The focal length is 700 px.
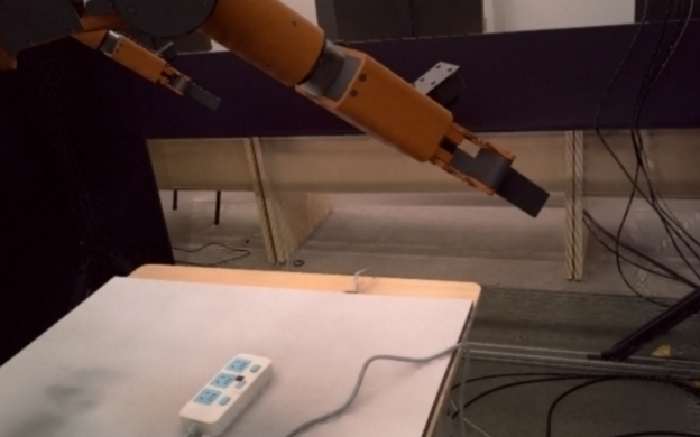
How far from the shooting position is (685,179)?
226.4 centimetres

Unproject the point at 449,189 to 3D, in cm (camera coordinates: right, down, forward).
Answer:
(36.1, -10.4, 255.7)

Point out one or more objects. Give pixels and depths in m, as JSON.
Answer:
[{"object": "white power strip", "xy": [201, 417], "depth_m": 1.022}]

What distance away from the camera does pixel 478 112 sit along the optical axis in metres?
2.370

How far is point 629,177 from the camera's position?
2254mm

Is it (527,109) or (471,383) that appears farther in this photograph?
(527,109)

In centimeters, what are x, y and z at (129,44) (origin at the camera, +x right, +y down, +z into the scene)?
(-35.4, -28.0, 113.0)

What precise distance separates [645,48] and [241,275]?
1.416 m

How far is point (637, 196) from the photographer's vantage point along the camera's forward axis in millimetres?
2338

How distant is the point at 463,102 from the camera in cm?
237.2

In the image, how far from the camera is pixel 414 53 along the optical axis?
7.737 ft

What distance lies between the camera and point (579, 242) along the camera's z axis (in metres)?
2.458

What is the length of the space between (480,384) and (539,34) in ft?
3.587

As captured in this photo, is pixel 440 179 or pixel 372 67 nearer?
pixel 372 67

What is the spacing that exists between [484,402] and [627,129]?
0.977m

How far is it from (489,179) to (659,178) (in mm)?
2028

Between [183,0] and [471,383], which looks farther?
[471,383]

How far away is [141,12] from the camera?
338 mm
